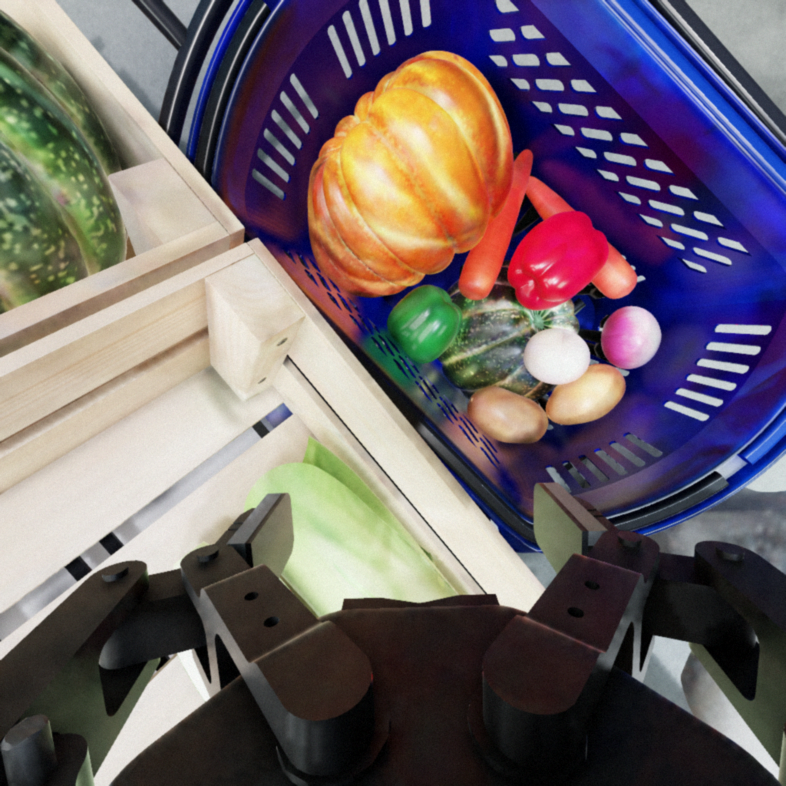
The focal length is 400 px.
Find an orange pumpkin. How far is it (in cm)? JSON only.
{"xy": [417, 178], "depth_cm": 31.3}
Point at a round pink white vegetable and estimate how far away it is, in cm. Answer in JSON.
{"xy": [627, 341], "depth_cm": 40.1}
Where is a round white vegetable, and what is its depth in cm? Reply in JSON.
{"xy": [562, 362], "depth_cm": 39.6}
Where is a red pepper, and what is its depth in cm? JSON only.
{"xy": [539, 285], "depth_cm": 38.9}
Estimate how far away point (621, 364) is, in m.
0.42
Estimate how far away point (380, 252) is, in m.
0.36
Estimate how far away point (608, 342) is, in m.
0.42
